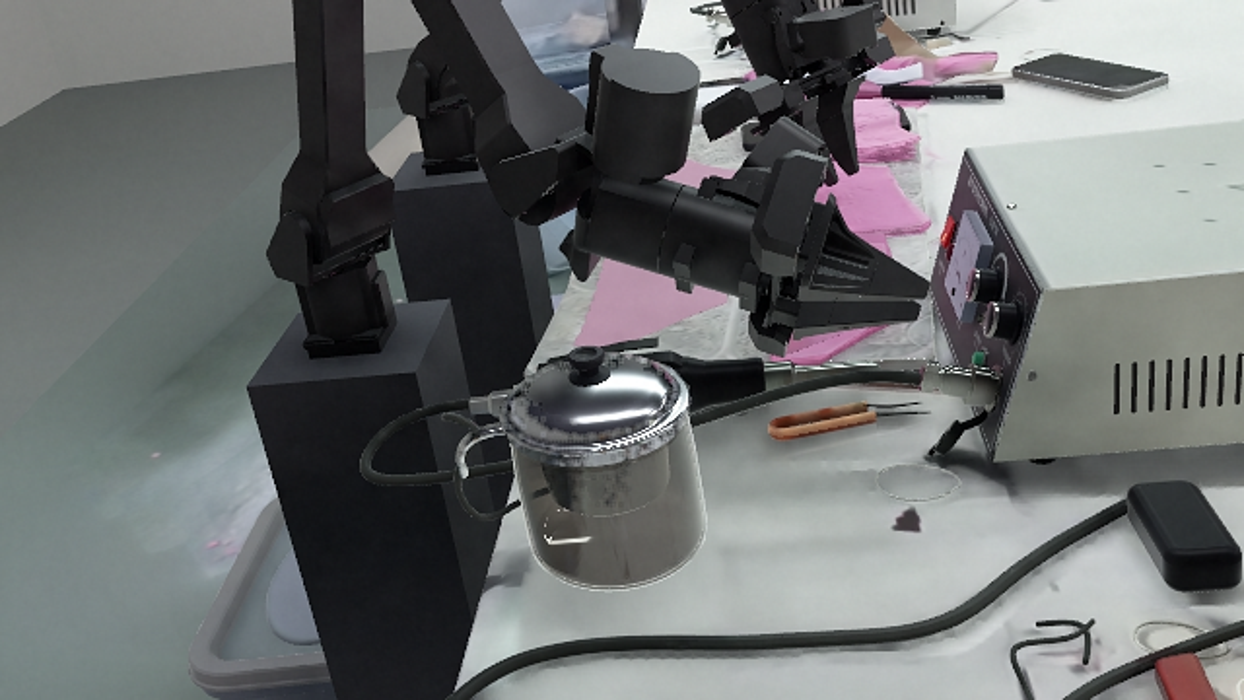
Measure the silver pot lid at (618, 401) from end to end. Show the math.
True size ≈ 10.8 cm
Edges: (503, 401), (690, 401)
Size in the image = 690 - 503 = 187 px
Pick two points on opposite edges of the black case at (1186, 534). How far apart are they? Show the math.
True size ≈ 4.1 cm
Edges: (1150, 556), (1218, 517)
Size in the image = sqrt((1218 - 1150)^2 + (556 - 517)^2) = 78 px
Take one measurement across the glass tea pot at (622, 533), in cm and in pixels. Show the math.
True size ≈ 10.2 cm
Edges: (525, 519), (703, 492)
Size in the image = sqrt((703 - 525)^2 + (519 - 492)^2) = 180 px
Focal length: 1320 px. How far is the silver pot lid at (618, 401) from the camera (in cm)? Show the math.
Depth = focal length * true size / size in the image = 1320 * 10.8 / 187 = 76.2 cm
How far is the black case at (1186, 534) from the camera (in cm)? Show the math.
Depth = focal length * true size / size in the image = 1320 * 4.1 / 78 = 69.4 cm
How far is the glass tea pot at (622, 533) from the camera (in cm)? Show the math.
Depth = focal length * true size / size in the image = 1320 * 10.2 / 180 = 74.8 cm
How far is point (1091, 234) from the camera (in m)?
0.791
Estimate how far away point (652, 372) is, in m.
0.736
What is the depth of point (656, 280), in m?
1.106
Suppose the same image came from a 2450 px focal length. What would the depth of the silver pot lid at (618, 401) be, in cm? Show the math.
Depth = focal length * true size / size in the image = 2450 * 10.8 / 187 = 141.5 cm
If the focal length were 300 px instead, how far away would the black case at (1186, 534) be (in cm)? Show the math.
Depth = focal length * true size / size in the image = 300 * 4.1 / 78 = 15.8 cm
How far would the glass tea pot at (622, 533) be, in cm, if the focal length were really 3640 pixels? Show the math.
Depth = focal length * true size / size in the image = 3640 * 10.2 / 180 = 206.3 cm
